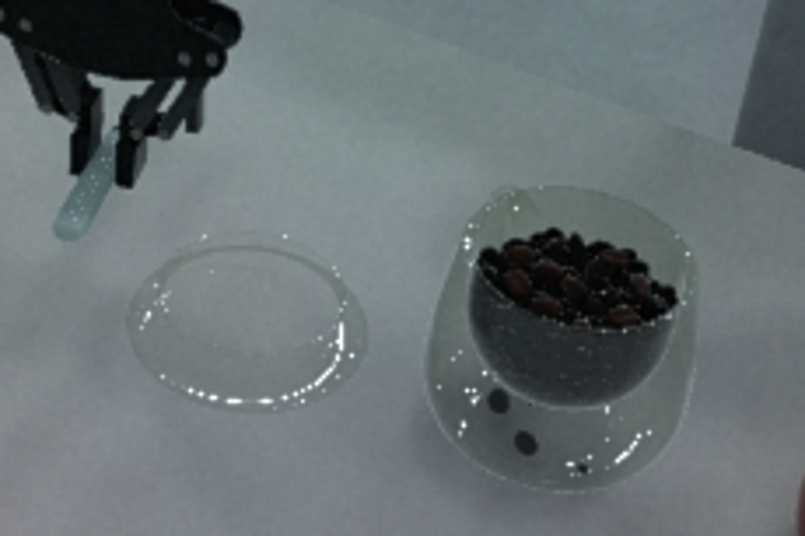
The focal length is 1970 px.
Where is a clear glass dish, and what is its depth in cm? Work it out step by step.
Position in the image: (243, 345)
Endpoints: (126, 322), (367, 322)
Span in pixels = 367 - 126 = 241 px
True span: about 9.1 cm
Depth = focal length * true span / span in pixels = 1970 * 9.1 / 241 = 74.4 cm
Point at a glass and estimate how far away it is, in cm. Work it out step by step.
Position in the image: (603, 425)
Endpoints: (527, 486), (600, 193)
Span in pixels = sqrt((600 - 527)^2 + (486 - 193)^2) = 302 px
True span: about 11.0 cm
Depth = focal length * true span / span in pixels = 1970 * 11.0 / 302 = 71.8 cm
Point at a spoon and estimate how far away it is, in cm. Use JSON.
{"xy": [71, 211], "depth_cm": 71.6}
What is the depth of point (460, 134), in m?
0.879
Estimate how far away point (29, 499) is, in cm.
67.1
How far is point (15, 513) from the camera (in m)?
0.665
